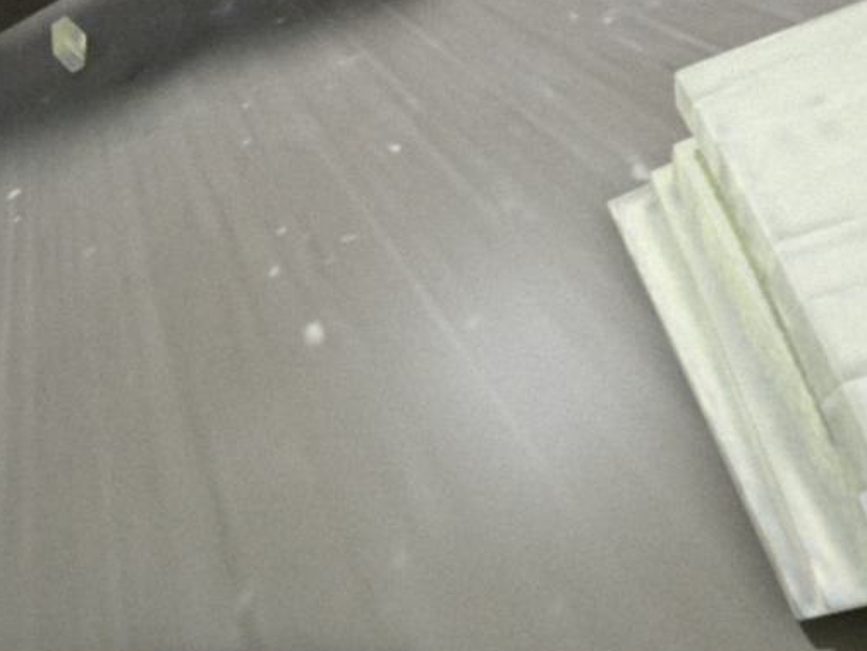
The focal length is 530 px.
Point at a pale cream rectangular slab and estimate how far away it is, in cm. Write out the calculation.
Pixel: (672, 279)
Edge pixels: (628, 192), (802, 619)
Size in pixels = √((802 − 628)² + (619 − 192)²) = 461 px
Physical size ≈ 8.8 cm
Distance = focal length × physical size / size in pixels = 530 × 8.8 / 461 = 10.1 cm
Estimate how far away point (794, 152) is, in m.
0.075
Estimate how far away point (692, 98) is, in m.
0.087
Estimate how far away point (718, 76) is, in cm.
8.8
